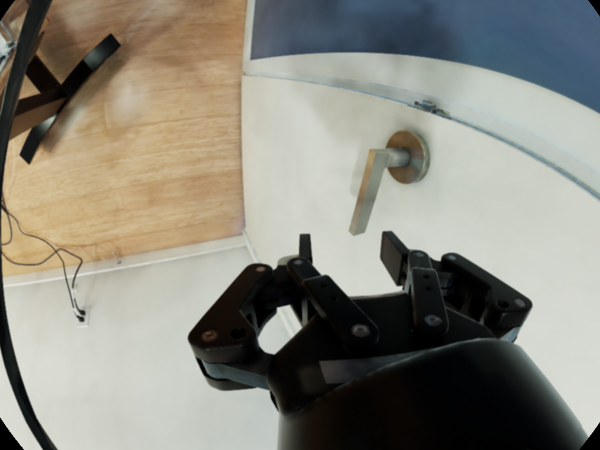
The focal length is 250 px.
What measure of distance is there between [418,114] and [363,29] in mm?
195

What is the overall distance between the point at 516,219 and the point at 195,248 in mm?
1350

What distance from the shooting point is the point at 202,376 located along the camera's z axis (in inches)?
28.76

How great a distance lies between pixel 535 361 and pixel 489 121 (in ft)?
0.842

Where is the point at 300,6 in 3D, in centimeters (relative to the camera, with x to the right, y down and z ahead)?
(0.1, -52.5, 43.4)

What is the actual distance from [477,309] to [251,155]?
0.952 metres

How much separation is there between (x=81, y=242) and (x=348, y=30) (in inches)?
57.32

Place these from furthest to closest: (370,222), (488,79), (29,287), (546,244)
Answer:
(29,287) > (370,222) > (488,79) > (546,244)

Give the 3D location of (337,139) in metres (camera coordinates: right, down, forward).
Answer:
(0.065, -0.147, 0.408)

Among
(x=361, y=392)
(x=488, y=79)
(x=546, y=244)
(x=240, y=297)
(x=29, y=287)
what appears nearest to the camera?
(x=361, y=392)

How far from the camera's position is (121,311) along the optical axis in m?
0.873

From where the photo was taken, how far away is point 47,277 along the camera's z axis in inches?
33.92

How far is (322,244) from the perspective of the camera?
0.546 metres

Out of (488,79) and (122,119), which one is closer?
(488,79)

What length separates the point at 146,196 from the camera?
3.384 ft

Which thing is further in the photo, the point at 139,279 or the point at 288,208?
the point at 139,279

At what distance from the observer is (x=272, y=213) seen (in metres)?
0.837

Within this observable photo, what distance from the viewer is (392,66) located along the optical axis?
0.865ft

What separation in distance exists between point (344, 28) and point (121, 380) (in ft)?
3.995

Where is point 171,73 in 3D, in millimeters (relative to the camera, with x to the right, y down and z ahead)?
(-525, -613, 788)

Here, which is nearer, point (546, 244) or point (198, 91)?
point (546, 244)

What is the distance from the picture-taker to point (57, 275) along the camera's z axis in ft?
2.940

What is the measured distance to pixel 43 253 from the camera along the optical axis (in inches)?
33.46
